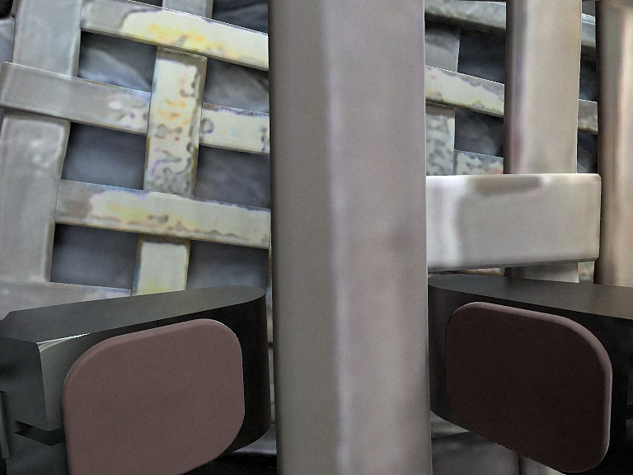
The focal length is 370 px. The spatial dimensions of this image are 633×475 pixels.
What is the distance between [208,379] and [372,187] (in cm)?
5.5

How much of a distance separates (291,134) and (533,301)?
0.063m

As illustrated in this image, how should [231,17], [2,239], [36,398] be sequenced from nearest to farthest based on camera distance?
[36,398], [2,239], [231,17]

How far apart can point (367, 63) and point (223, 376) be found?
7.7 centimetres

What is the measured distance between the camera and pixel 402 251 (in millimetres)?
87

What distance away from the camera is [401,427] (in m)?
0.088

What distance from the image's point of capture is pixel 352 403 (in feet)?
0.283

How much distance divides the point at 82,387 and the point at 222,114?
218 mm

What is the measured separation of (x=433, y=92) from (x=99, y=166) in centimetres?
23.8

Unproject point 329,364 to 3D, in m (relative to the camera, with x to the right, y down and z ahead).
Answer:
(0.003, 0.029, 0.085)

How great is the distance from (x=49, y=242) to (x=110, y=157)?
0.066m

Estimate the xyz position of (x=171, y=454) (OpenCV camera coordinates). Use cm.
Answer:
(-2.8, 4.2, 7.2)

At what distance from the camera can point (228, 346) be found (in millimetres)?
78

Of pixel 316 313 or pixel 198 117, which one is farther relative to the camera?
pixel 198 117

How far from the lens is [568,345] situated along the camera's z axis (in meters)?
0.066

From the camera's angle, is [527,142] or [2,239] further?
[2,239]

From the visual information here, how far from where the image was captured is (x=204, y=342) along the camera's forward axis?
7.5 cm

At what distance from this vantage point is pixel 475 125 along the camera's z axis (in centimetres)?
28.6

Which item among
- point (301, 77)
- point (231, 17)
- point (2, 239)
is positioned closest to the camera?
point (301, 77)

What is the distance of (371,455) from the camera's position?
3.42 inches

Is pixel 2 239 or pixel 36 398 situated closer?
pixel 36 398

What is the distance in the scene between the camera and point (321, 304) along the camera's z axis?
3.35 inches

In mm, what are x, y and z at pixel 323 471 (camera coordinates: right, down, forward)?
(2, 54, 85)
